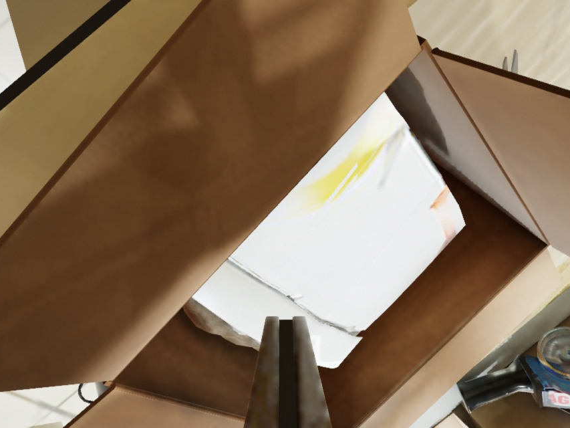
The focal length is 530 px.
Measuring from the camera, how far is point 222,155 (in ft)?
0.657

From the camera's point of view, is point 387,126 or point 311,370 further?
point 387,126

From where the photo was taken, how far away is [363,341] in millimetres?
460

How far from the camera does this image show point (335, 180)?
283mm

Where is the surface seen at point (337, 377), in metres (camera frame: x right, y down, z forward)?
(0.045, 0.142, 0.460)

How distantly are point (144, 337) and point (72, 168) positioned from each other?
0.129 metres

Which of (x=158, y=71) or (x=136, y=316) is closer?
(x=158, y=71)

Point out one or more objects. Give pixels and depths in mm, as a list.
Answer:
- tape gun (562, 356): 821 mm

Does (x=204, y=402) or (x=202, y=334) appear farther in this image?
(x=202, y=334)

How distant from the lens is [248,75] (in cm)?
17.9

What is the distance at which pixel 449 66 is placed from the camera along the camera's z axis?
241 millimetres

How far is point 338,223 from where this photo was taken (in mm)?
308

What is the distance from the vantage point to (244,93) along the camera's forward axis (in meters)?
0.183

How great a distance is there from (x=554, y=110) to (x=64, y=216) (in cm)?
18.5

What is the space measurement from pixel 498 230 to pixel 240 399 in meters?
0.243

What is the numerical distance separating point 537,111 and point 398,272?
17.6cm

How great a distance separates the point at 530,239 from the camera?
413 millimetres

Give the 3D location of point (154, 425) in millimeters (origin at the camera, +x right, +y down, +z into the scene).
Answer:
(-76, 123, 309)
